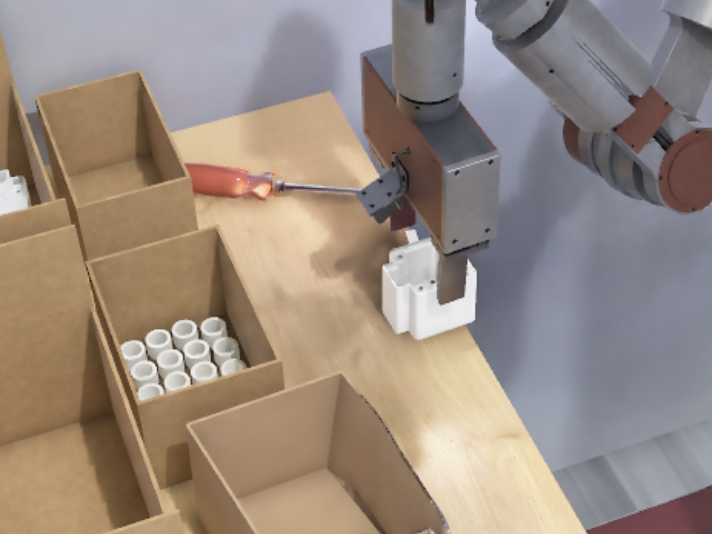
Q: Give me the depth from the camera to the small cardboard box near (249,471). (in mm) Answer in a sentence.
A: In this image, the depth of the small cardboard box near (249,471) is roughly 1093 millimetres.
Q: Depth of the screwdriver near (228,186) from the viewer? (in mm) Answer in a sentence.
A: From the lens, the screwdriver near (228,186) is about 1338 millimetres away.
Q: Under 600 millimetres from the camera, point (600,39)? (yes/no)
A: No.
